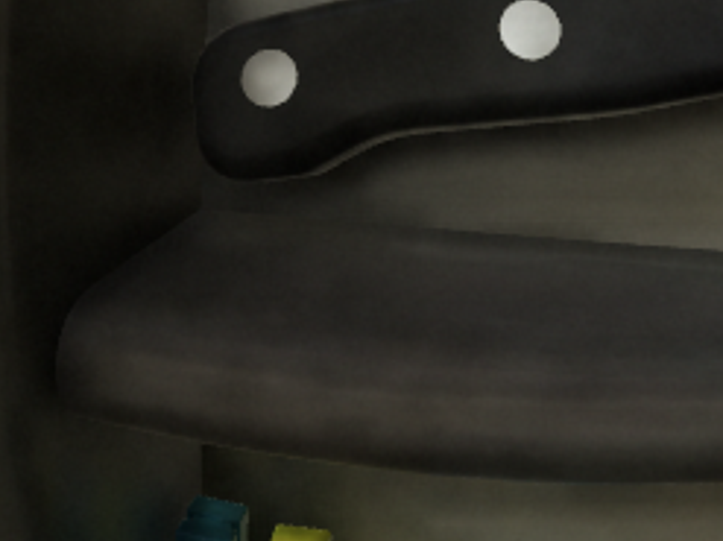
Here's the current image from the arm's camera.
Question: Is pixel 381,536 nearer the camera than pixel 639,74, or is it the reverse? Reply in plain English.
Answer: Pixel 639,74, by the look of it.

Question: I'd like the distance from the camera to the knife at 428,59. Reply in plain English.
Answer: It's 7.4 centimetres away.

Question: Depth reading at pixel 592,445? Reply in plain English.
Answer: Maybe 6.3 centimetres.

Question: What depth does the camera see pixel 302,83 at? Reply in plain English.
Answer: Roughly 7.7 centimetres.

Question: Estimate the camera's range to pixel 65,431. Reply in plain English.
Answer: Looks like 7.0 centimetres.

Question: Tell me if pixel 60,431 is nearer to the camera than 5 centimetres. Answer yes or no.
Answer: no

